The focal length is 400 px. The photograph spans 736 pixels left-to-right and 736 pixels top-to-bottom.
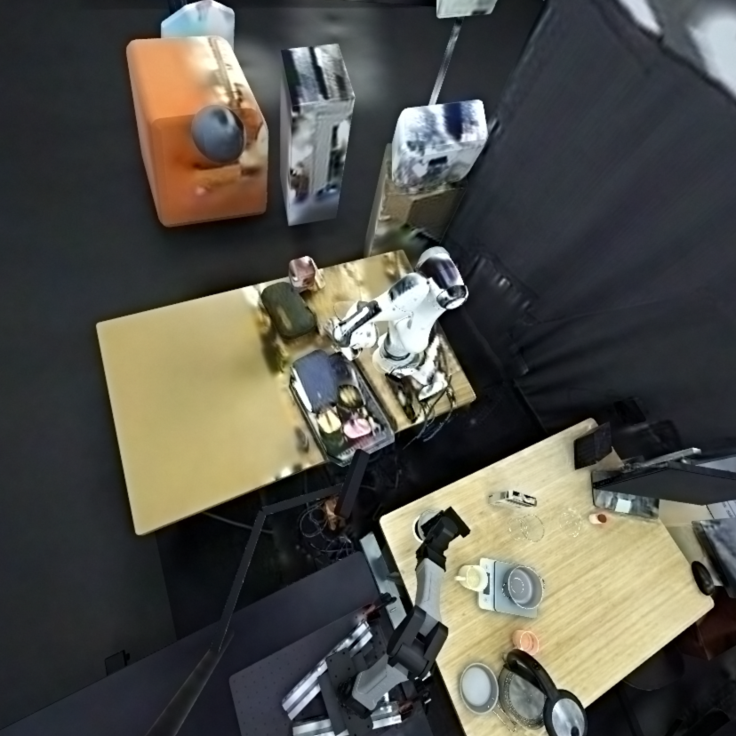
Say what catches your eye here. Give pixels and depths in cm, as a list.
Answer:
- grey pot (530, 587): 140.7 cm
- small grey pan (476, 689): 129.0 cm
- glass kettle (518, 695): 119.9 cm
- black computer monitor (641, 477): 129.6 cm

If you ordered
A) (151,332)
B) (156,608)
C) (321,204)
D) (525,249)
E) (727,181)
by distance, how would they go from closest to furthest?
(727,181), (151,332), (156,608), (525,249), (321,204)

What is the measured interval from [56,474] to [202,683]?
174.3 centimetres

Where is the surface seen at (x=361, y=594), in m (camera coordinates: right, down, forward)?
(-0.025, 0.728, 1.341)

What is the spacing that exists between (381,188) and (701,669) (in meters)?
3.044

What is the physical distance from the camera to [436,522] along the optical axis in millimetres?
1326

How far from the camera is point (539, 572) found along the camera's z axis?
1460 mm

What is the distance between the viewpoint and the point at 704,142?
4.263 feet

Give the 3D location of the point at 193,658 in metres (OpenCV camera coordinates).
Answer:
(-0.508, 0.834, 1.197)

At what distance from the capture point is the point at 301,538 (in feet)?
6.833

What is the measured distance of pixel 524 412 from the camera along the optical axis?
260.9cm

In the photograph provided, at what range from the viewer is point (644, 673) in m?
1.688

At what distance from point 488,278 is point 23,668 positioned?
2923 millimetres

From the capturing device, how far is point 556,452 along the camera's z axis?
5.435 ft

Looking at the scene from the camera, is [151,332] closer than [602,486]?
No

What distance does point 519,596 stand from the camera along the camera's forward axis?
1389 mm

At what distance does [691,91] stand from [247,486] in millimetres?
1999

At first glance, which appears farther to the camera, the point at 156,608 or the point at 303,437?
the point at 156,608
